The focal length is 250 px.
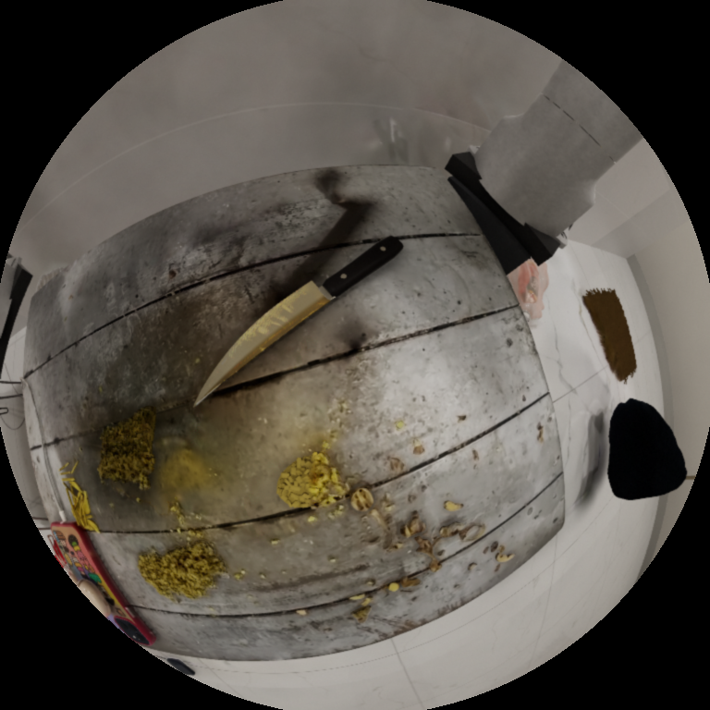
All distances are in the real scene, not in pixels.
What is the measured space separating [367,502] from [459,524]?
0.081 metres

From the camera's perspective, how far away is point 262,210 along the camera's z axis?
185 mm

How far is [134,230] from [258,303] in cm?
18.1

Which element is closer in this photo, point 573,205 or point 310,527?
point 310,527

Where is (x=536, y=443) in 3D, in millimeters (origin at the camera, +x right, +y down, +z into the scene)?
(170, 83, 180)

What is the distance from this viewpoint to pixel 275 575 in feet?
0.412

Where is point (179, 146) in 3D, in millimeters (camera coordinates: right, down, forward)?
(-283, -337, 228)

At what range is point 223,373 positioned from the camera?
150 mm

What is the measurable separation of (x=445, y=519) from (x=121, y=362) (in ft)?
0.931

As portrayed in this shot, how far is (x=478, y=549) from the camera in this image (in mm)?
151

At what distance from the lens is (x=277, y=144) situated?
0.997 feet

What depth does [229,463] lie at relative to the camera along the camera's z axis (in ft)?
0.462

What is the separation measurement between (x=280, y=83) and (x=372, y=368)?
1.349 ft

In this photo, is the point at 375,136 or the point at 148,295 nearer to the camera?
the point at 148,295

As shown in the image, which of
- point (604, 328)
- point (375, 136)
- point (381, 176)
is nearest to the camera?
point (381, 176)

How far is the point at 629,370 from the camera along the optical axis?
67.0 centimetres

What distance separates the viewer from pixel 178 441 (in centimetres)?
13.7

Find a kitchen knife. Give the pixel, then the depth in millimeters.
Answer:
(271, 325), 161 millimeters

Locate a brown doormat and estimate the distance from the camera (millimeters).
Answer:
[601,314], 684 millimeters
